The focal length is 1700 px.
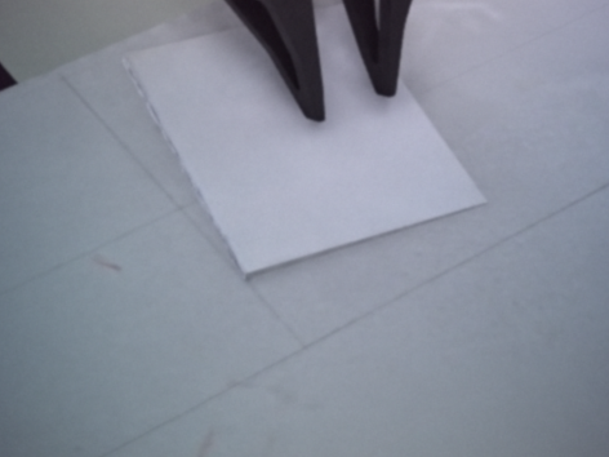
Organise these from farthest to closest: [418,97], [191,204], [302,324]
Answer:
[418,97], [191,204], [302,324]

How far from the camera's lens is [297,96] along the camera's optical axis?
0.721 metres

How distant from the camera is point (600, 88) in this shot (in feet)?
2.441

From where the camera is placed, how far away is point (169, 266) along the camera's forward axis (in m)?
0.668

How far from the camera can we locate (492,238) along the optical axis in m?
0.678

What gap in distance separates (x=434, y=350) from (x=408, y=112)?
0.439ft

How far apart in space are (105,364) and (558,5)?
289 mm

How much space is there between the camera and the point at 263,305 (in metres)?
0.653

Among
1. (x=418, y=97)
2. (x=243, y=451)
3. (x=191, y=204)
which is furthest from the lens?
(x=418, y=97)

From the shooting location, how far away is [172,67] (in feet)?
2.461

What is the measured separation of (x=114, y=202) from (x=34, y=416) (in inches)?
4.45

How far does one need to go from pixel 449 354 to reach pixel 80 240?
155 millimetres

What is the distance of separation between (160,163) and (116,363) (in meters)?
0.110

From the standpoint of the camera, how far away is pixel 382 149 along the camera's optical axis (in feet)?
2.340

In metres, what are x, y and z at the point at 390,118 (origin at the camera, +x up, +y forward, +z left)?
(0.047, 0.728, -0.037)

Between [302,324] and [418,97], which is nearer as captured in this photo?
[302,324]

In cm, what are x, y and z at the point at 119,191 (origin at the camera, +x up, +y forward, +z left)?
(1.5, 69.8, 7.6)

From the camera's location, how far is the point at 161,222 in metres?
0.685

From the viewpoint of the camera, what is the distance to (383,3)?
0.705m

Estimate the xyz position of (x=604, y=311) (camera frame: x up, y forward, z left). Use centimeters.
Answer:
(-3.2, 65.0, -11.5)

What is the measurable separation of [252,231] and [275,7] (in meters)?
0.089

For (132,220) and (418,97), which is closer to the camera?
(132,220)

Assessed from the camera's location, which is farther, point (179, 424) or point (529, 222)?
point (529, 222)
